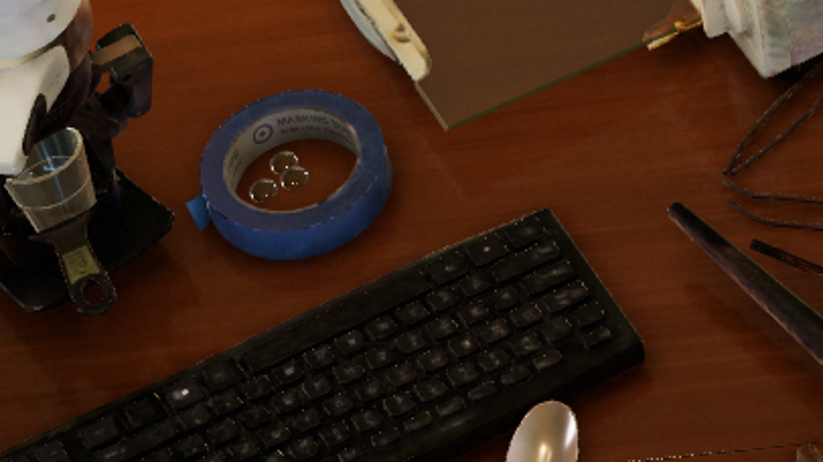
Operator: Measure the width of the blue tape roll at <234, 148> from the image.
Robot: roughly 0.11 m
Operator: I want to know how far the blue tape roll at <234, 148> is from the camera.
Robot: roughly 2.45 m
